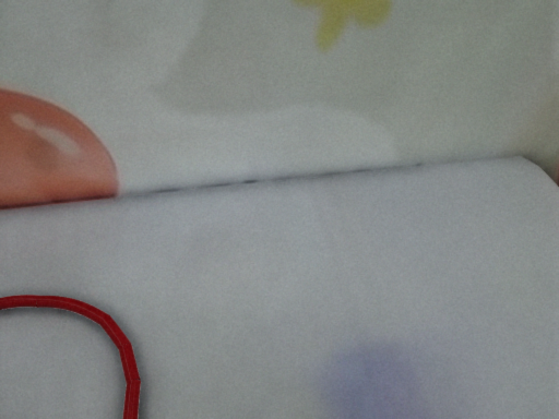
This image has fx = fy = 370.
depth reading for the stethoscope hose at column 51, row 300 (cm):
25
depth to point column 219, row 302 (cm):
28
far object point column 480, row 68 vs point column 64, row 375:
point column 480, row 68
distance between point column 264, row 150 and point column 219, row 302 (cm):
13
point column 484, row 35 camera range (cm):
29
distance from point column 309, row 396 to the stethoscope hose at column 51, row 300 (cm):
19
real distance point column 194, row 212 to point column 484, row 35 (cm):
27
